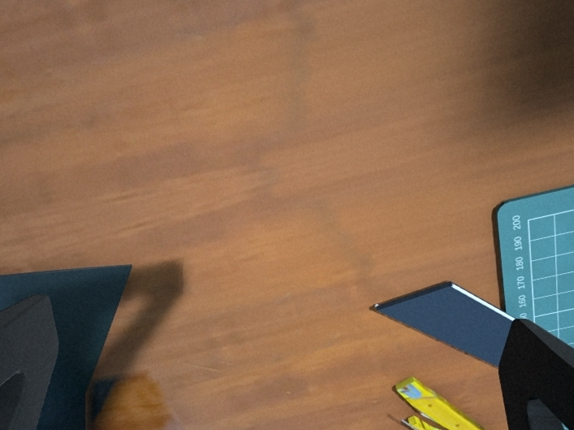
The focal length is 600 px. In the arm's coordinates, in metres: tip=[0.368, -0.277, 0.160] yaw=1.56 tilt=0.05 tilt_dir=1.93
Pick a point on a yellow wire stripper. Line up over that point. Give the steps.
Yellow wire stripper: at (423, 401)
Spot straight below the gripper: (277, 125)
Gap right in the picture ≈ 0.072 m
Gap up in the picture ≈ -0.132 m
Picture right, in the arm's axes = (cos(yaw), sin(yaw)) = (cos(1.56), sin(1.56)) = (0.011, 1.000)
Picture up, in the arm's axes = (-sin(yaw), cos(yaw)) = (-1.000, 0.011)
Move = gap right × picture right + gap up × picture up = 0.072 × (0.011, 1.000) + (-0.132) × (-1.000, 0.011) = (0.133, 0.071) m
New position = tip + move = (0.368, -0.277) + (0.133, 0.071) = (0.501, -0.206) m
Length of the move = √(0.133² + 0.071²) = 0.151 m
Lined up before moving (within 0.02 m)? 0.151 ≥ 0.02, so no
